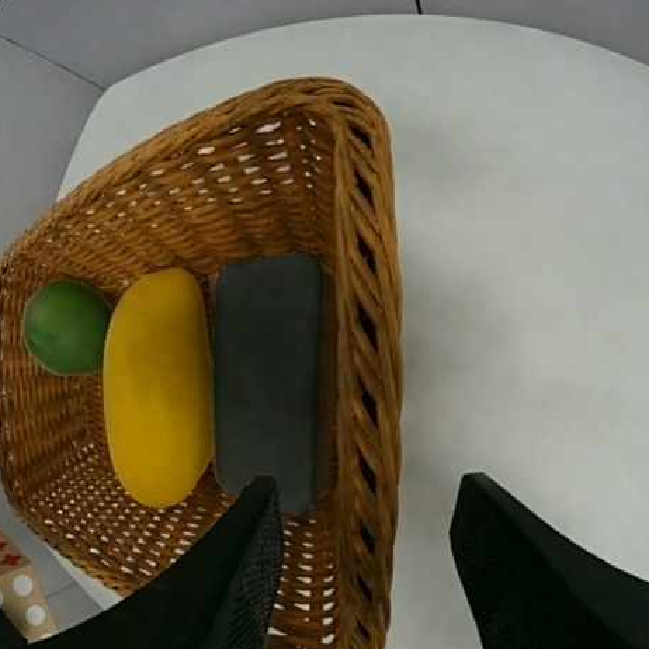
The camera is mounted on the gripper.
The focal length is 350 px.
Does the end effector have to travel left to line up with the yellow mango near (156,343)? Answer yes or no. yes
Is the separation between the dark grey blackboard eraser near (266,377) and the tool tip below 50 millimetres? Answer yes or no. no
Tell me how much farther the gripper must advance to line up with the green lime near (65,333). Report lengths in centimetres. 9 centimetres
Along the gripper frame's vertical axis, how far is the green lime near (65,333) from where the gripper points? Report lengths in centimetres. up 3 centimetres
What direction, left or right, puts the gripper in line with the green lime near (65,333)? left
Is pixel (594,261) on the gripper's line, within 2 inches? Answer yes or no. no
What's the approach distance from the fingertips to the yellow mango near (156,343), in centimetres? 6 centimetres
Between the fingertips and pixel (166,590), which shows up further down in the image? pixel (166,590)
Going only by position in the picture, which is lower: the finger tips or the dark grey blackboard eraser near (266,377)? the finger tips
